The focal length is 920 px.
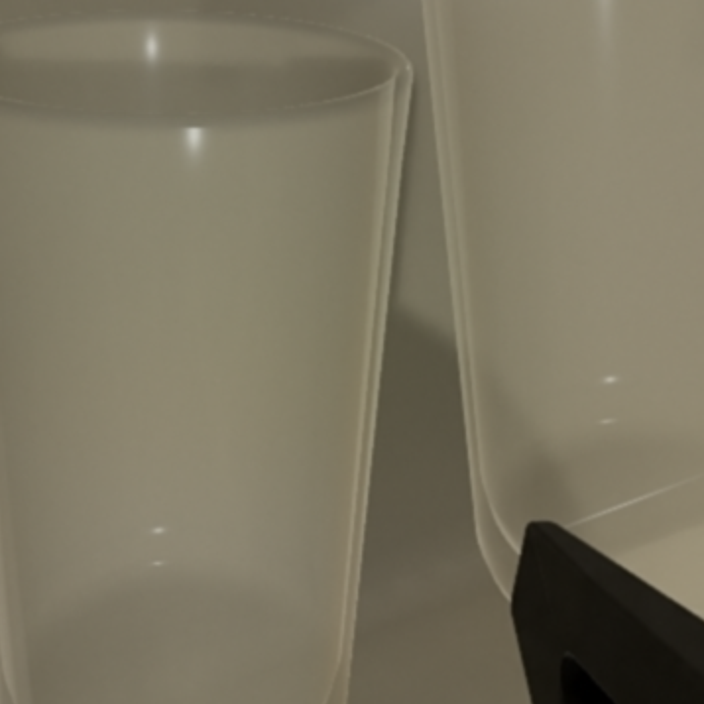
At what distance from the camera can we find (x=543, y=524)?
11.0 centimetres

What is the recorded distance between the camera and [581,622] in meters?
0.10

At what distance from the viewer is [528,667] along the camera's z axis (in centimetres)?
11.3

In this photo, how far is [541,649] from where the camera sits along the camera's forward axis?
0.11 metres

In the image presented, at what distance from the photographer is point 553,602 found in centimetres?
10.4

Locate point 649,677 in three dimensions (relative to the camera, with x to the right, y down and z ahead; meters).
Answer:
(0.025, 0.028, 0.085)

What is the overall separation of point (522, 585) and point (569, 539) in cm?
1.2

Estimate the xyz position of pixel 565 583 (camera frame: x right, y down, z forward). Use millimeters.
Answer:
(22, 24, 101)

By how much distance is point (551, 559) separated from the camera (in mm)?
105

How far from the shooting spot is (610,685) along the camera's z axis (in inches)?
3.63

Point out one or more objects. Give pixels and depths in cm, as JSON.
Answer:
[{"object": "clear glass", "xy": [213, 498], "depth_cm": 11.3}]

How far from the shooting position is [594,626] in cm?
9.5
